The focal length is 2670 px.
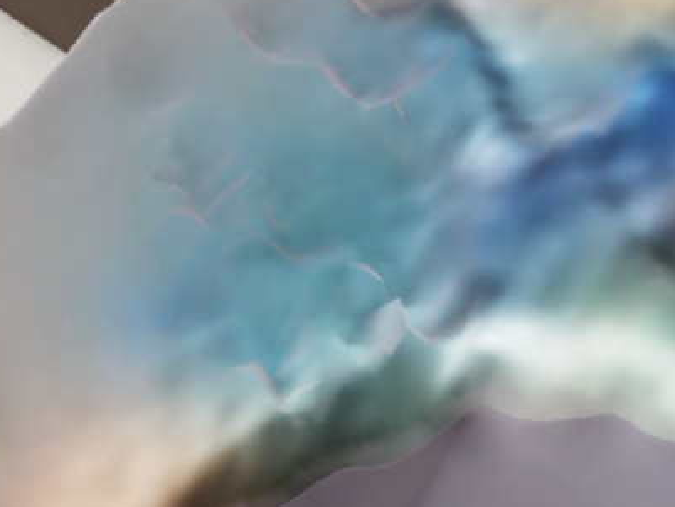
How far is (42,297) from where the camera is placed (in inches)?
12.70

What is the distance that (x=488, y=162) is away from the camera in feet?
1.037

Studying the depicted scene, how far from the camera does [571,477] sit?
295 mm

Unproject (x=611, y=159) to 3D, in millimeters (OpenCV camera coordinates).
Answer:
(32, -11, 309)

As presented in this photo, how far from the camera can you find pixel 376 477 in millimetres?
300

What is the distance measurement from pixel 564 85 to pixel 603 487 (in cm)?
5.5

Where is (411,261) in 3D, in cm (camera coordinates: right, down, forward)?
(0.9, 0.1, 31.3)

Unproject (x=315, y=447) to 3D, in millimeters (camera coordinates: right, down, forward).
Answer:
(-2, 22, 298)

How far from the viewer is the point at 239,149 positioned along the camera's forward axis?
328 mm

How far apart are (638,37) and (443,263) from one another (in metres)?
0.038

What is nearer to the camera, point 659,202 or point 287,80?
point 659,202

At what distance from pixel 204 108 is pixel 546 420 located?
67mm

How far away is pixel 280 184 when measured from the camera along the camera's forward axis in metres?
0.325

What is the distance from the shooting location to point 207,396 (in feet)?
1.010

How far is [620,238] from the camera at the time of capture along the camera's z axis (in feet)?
0.984

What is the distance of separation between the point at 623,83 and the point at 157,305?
0.061 meters

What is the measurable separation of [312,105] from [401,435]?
50mm

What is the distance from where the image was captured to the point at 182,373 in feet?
1.017

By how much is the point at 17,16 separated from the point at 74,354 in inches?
10.78
